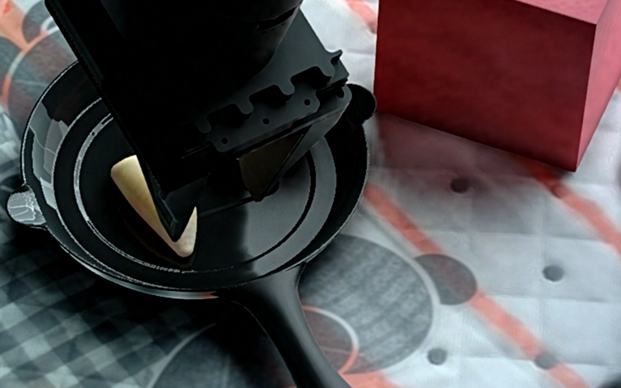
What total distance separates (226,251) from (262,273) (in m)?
0.02

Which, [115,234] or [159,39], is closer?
[159,39]

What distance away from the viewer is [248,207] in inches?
50.54

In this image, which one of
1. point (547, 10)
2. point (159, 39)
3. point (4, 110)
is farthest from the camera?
point (4, 110)

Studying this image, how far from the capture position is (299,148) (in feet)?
3.91

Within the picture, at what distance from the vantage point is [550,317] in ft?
4.10

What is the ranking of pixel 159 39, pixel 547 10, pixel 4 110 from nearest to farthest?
pixel 159 39 → pixel 547 10 → pixel 4 110

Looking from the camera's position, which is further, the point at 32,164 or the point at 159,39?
the point at 32,164

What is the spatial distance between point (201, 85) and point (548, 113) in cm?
20.9

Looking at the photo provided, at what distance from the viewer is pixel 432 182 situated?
1.30 metres

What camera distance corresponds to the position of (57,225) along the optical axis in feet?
4.16

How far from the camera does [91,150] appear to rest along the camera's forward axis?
130.2 centimetres

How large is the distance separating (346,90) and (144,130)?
0.09 metres

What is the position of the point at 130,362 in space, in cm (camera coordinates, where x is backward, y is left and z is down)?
(-123.1, 7.8, 7.3)

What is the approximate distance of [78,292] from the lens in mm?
1253

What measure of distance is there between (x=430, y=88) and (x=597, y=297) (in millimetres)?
125

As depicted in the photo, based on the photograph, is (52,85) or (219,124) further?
(52,85)

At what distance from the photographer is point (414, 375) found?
4.034ft

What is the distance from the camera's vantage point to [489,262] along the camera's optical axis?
1.27 metres

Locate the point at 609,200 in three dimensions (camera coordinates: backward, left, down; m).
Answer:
(-1.295, -0.136, 0.003)

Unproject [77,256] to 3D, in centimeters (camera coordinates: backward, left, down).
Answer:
(-124.0, 10.1, 2.7)

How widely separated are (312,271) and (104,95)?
0.14 metres

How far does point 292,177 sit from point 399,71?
6.9 centimetres
